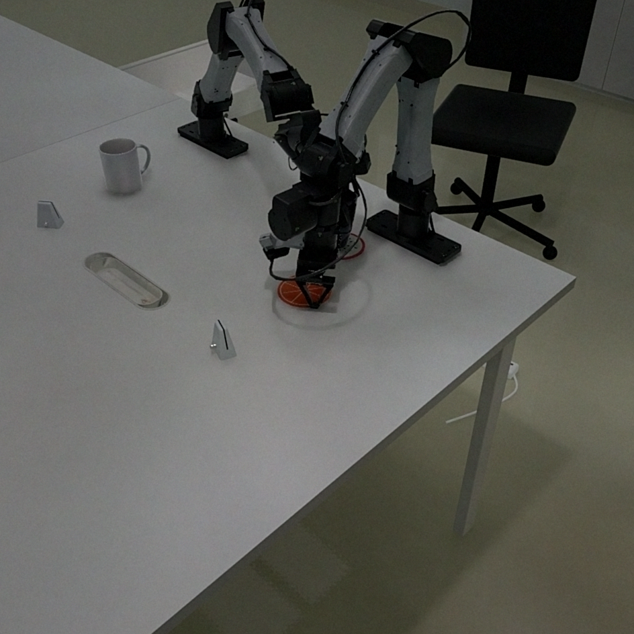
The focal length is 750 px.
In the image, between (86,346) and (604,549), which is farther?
(604,549)

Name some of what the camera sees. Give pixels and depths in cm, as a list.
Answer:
- recessed slot insert (142, 285): 141.0 cm
- grey wedge-shaped block (224, 338): 120.3 cm
- white mug (113, 158): 157.9 cm

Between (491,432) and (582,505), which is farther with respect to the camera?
(582,505)

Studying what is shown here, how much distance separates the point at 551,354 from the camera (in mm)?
2359

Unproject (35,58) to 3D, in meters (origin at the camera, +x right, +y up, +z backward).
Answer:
(-0.859, 0.787, -2.275)

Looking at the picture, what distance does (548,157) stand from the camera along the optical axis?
2.406 meters

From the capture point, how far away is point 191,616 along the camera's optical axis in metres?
1.666

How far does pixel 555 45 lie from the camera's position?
2629 mm

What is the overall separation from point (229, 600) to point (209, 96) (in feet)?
3.749

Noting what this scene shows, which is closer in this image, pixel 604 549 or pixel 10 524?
pixel 10 524

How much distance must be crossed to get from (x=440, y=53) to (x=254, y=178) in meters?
0.607

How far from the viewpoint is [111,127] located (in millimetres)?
1902

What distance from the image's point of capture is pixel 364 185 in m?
1.676

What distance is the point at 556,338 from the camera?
2418 mm

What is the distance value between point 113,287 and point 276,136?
0.406 metres

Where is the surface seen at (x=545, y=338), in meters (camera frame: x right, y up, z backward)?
(0.741, -0.071, -2.417)

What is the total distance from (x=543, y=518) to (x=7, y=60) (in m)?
2.018

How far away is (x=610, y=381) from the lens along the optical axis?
2263 mm
